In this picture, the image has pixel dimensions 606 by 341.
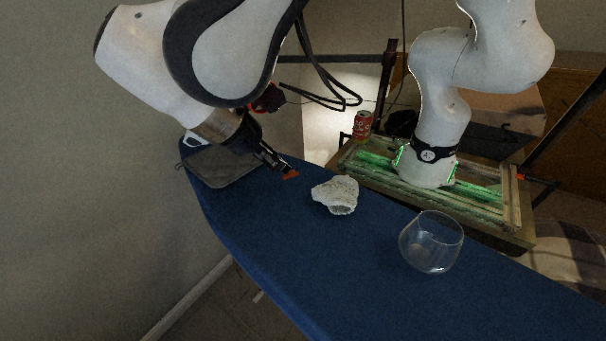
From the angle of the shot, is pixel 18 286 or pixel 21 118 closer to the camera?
pixel 21 118

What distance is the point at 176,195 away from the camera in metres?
0.864

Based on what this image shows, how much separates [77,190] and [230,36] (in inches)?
29.83

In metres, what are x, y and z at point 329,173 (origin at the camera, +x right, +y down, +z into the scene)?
(0.079, 0.010, 0.609)

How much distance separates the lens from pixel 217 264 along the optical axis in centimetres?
124.0

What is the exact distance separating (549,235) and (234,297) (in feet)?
4.530

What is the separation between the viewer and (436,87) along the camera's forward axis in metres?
0.480

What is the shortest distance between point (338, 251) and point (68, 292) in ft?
3.002

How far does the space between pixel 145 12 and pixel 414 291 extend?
0.549 m

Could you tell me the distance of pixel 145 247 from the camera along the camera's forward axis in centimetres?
83.8

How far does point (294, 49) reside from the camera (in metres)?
1.096

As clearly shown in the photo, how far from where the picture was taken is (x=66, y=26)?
1.586 feet

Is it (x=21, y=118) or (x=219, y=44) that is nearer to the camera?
(x=219, y=44)

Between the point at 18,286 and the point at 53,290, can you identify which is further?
the point at 53,290

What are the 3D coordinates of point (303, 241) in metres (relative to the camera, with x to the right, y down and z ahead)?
(0.001, 0.150, 0.441)

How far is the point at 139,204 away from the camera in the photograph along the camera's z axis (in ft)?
2.490

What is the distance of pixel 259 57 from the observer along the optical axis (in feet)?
0.650
